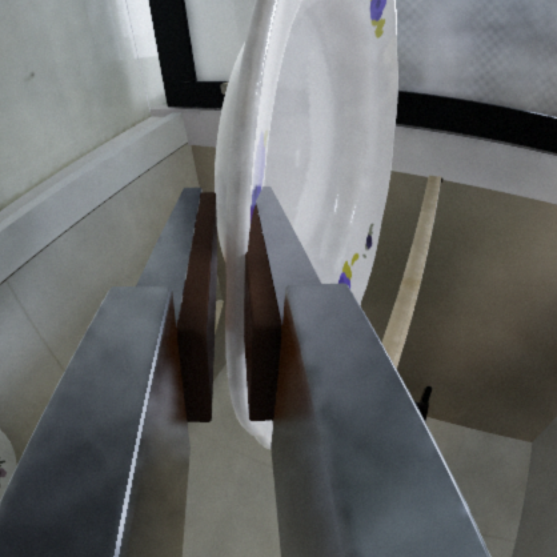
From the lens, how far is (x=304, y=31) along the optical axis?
123 mm

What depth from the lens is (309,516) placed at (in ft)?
0.079

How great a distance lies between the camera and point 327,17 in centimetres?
13.2

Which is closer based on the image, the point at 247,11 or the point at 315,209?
the point at 315,209

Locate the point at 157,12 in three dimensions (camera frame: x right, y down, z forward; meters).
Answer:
(-0.152, -0.354, 0.423)

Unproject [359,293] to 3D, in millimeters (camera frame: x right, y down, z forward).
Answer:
(45, 9, 218)

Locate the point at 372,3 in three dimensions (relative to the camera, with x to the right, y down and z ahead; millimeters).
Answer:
(46, -120, 143)

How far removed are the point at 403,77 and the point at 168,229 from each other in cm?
40.7

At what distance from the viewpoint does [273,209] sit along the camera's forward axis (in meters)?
0.068

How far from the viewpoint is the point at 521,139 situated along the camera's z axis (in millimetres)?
352

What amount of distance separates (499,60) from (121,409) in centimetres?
44.0

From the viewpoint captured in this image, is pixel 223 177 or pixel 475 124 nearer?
pixel 223 177

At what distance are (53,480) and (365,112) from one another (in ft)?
0.671

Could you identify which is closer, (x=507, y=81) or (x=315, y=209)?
(x=315, y=209)

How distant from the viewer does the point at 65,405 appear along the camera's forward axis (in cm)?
2.2

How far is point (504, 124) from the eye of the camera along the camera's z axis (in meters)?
0.352

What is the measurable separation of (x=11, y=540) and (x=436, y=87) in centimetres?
45.1

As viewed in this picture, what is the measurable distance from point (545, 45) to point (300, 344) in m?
0.436

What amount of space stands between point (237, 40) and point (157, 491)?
1.642ft

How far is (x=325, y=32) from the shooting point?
13.9 centimetres

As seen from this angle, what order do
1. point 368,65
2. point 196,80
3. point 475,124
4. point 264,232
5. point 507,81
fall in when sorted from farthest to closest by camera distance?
point 196,80
point 475,124
point 507,81
point 368,65
point 264,232

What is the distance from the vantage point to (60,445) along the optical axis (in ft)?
0.064

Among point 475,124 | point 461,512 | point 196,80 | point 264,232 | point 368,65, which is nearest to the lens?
point 461,512
